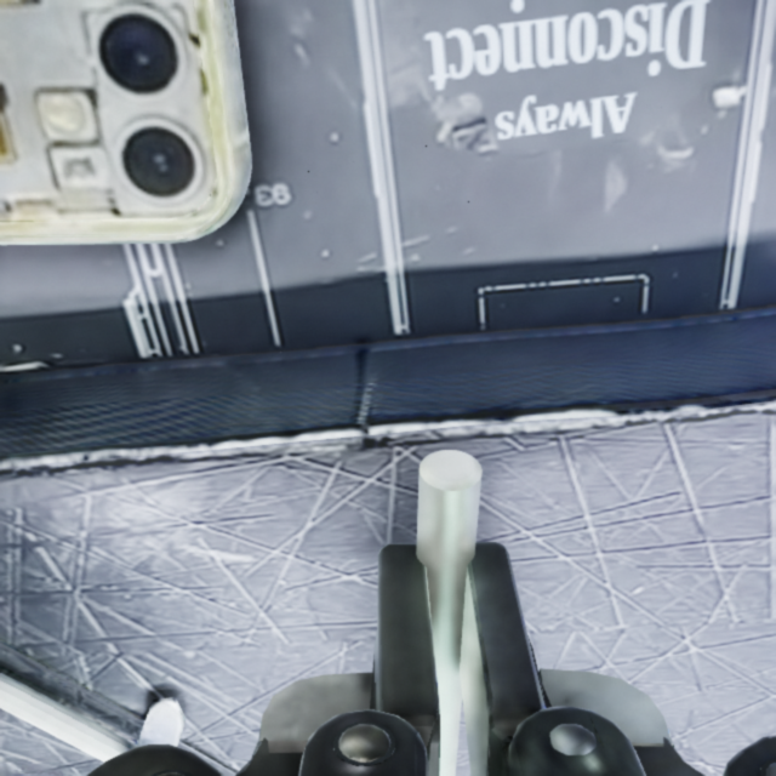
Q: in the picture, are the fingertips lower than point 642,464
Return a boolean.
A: true
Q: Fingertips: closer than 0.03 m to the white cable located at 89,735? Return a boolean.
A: false
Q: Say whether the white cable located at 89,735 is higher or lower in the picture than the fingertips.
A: lower
